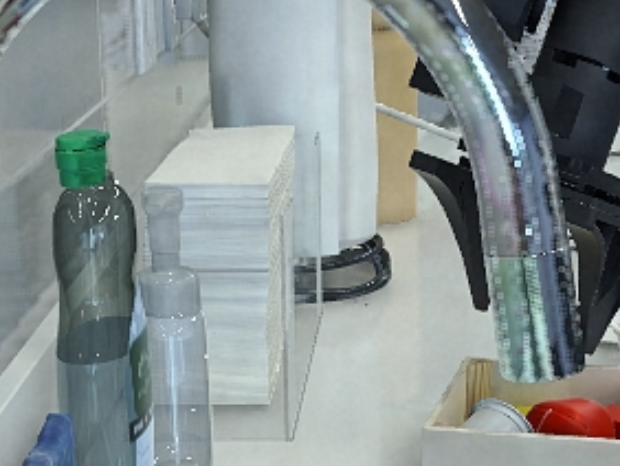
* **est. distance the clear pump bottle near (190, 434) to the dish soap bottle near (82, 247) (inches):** 6
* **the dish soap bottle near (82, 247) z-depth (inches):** 35
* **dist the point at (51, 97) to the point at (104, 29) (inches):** 7
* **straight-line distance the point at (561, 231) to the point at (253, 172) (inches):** 25
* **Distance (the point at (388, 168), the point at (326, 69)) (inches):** 13
